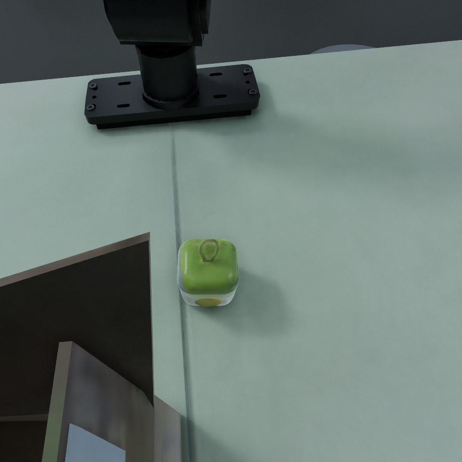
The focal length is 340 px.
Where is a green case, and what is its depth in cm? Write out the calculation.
Pixel: (217, 267)
Edges: (177, 266), (238, 266)
Span in pixels = 238 - 177 = 61 px
Real span ≈ 4.6 cm
Distance = focal length · real span / span in pixels = 340 · 4.6 / 61 = 25.6 cm
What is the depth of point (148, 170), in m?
0.364
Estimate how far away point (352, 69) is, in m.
0.428
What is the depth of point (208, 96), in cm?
38.8
